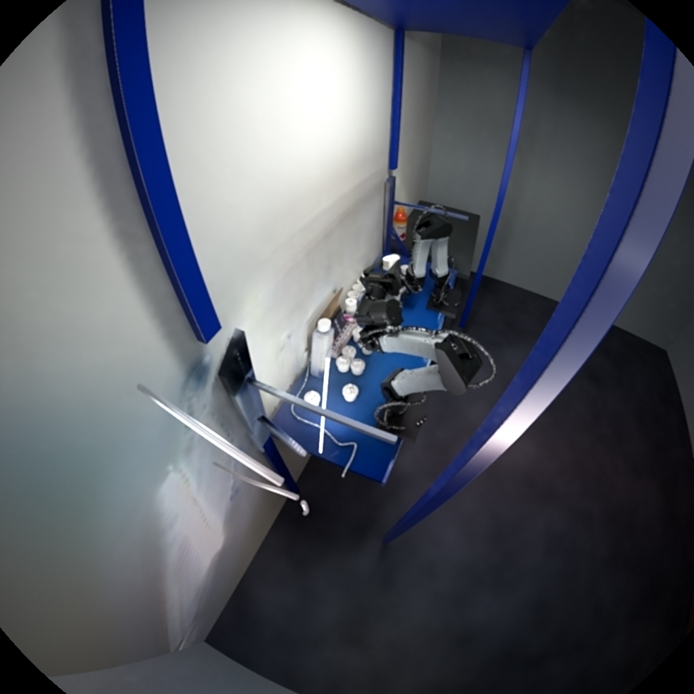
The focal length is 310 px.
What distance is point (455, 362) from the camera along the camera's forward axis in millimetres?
620

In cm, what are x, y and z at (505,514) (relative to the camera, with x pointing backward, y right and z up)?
(-133.2, 85.5, -89.9)

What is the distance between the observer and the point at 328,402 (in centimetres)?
100.3

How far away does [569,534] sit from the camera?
1.188 m

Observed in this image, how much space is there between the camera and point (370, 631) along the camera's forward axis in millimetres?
977

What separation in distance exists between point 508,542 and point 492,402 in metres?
0.885

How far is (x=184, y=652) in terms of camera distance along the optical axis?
2.228ft

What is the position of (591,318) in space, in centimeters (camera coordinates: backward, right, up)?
(-17.2, 17.6, 2.0)

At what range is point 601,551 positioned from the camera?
1068 millimetres

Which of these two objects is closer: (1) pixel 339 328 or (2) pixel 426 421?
(1) pixel 339 328

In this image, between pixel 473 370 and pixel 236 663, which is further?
pixel 236 663

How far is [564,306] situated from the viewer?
20.9 centimetres

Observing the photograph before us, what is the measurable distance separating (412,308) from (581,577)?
179.2cm

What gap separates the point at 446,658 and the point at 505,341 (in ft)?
6.977

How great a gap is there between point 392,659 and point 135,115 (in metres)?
1.885

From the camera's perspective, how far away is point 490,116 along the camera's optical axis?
1694 mm

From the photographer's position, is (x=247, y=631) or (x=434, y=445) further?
(x=434, y=445)

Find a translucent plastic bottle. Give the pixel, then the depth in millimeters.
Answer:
(317,362), 1013 millimeters
